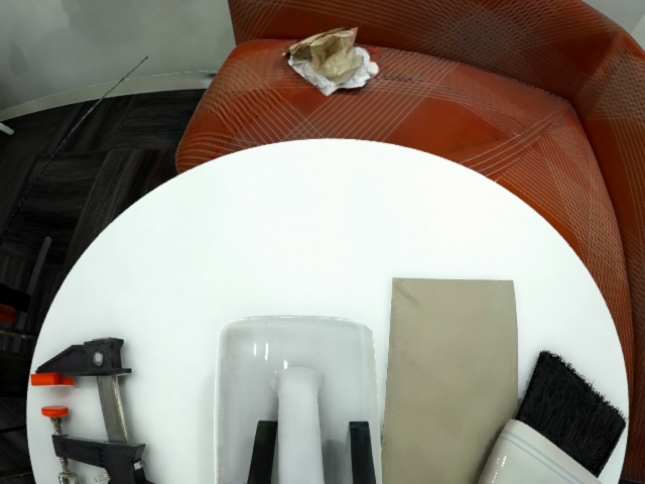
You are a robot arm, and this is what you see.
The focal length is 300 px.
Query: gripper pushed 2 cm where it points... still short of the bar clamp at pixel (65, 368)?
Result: yes
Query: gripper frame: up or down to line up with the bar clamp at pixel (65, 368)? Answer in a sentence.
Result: The gripper should go down.
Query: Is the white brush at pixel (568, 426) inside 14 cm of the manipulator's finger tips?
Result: no
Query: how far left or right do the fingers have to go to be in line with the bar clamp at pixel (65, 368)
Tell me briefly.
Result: Estimate: 20.4 cm left.
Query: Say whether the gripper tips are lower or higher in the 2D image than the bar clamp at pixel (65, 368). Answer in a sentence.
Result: In the 2D image, the gripper tips appear lower than the bar clamp at pixel (65, 368).
